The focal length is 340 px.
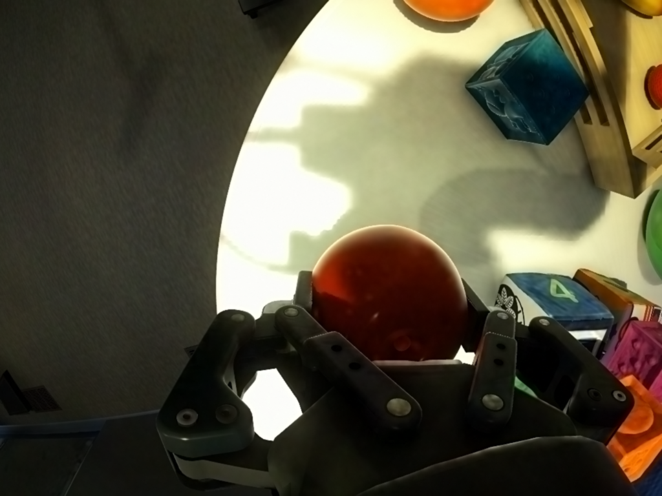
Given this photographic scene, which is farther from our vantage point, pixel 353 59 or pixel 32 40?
pixel 32 40

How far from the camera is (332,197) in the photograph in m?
0.24

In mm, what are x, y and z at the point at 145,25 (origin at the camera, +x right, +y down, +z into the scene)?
(-751, -900, 1027)

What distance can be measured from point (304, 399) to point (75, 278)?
1.82 meters

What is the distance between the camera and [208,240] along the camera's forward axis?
1.35 m

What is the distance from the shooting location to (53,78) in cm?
105.2

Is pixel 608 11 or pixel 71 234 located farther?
pixel 71 234

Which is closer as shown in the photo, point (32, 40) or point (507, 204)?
point (507, 204)

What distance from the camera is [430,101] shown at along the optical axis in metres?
0.22

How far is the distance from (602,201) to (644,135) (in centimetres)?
8.9

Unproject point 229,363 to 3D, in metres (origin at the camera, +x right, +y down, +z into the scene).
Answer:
(-0.029, 0.034, 0.092)

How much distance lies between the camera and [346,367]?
0.09 metres

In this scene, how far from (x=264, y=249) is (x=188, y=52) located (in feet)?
4.05

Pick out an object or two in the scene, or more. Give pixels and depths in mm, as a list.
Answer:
- teal block (519, 82): 166 mm

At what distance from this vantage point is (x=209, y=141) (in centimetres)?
121.7

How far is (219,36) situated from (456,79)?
1.22 meters

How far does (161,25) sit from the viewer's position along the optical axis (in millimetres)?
1035

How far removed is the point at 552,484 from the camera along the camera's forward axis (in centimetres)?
3.1
